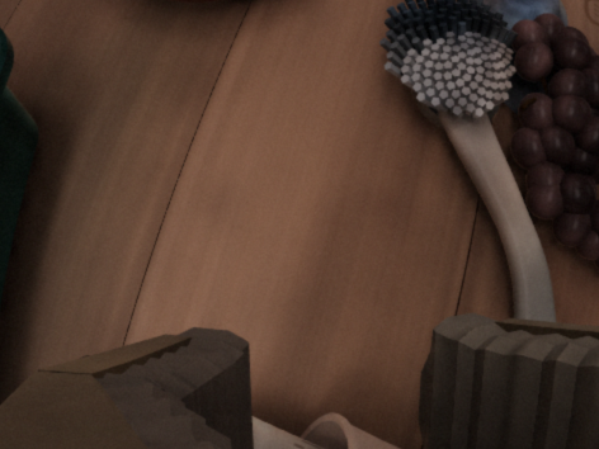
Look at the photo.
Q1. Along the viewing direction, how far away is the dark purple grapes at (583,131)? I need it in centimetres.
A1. 22.5 centimetres.

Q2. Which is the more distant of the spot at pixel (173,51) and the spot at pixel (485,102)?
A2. The spot at pixel (173,51).

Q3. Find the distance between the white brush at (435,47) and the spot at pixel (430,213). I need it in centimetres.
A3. 8.3 centimetres.

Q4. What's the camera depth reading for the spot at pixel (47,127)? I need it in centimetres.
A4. 24.4 centimetres.

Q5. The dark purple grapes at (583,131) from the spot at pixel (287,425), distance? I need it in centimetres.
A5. 20.8 centimetres.

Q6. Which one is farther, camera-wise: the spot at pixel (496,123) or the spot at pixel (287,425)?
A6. The spot at pixel (496,123).

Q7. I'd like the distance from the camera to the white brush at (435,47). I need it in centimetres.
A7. 22.3 centimetres.

